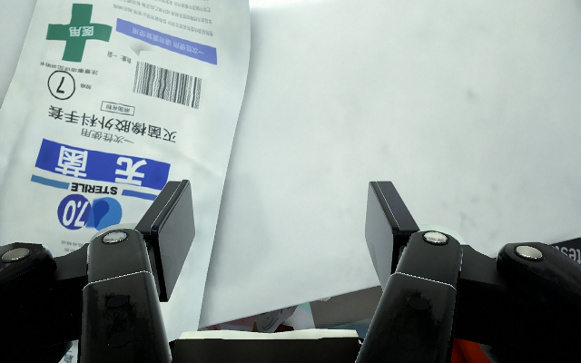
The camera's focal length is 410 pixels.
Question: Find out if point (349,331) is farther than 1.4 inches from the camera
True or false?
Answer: True.

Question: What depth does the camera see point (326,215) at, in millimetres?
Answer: Point (326,215) has a depth from the camera of 231 millimetres.

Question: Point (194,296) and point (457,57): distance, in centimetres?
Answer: The estimated distance from point (457,57) to point (194,296) is 21.1 centimetres.

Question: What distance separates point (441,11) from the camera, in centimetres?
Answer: Point (441,11) sits 26.3 centimetres from the camera.

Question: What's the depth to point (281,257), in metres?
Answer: The range from the camera to point (281,257) is 0.225 metres.

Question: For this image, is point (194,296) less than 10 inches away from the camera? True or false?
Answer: True.

